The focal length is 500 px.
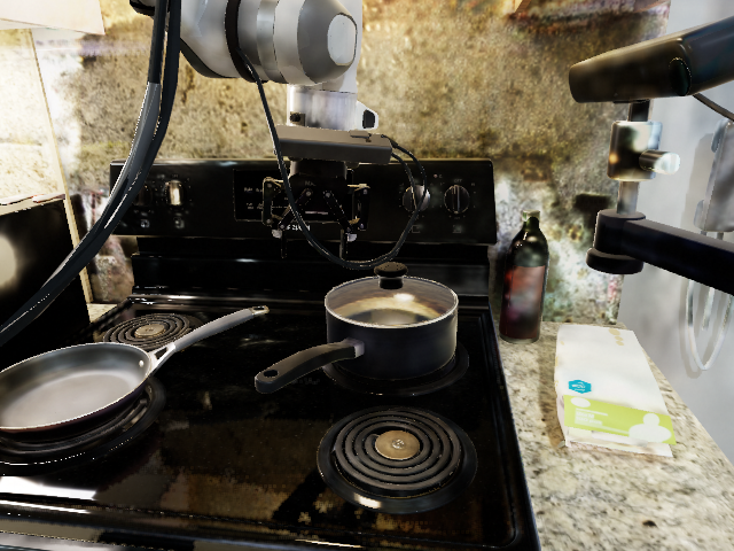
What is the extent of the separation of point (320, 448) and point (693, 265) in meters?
0.458

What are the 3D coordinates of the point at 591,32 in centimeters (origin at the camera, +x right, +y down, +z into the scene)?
(38.7, -41.8, 86.7)

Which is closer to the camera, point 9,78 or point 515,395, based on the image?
point 515,395

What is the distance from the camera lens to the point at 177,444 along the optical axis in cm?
62.7

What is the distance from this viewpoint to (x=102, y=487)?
561mm

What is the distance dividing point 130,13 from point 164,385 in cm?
72.7

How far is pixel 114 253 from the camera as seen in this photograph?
117.3cm

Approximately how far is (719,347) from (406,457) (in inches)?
32.23

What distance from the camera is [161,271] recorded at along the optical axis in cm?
107.9

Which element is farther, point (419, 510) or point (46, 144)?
point (46, 144)

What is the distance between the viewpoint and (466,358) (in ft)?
2.651

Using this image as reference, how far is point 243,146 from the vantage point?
3.396ft

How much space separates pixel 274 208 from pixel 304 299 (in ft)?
0.644

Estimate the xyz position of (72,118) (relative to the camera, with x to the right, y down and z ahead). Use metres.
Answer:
(-0.628, -0.334, 1.074)

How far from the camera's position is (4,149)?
3.656ft

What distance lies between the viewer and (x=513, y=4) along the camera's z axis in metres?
0.871

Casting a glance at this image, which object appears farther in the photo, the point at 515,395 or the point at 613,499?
the point at 515,395
